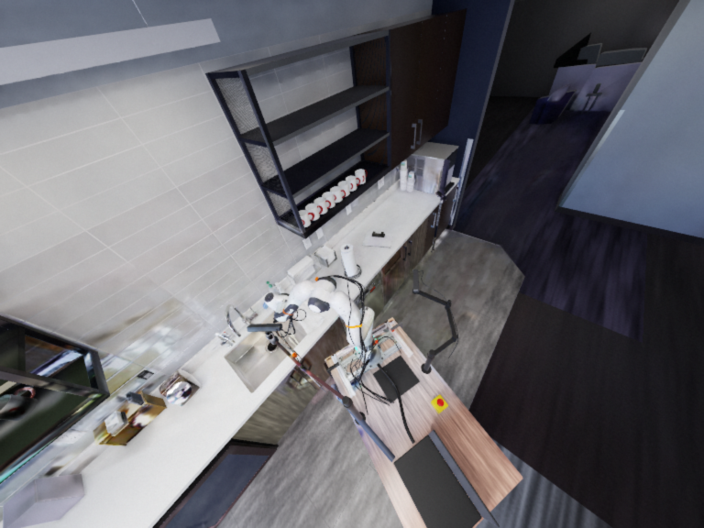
Find the distance between the black rectangular panel at <431, 489> and the camera.
About 1.083 metres.
How far back from the lens is the pale grey block at <36, 496>?
About 1.082 metres.
Point <82, 111> is how far from the camera?
About 0.823 metres.
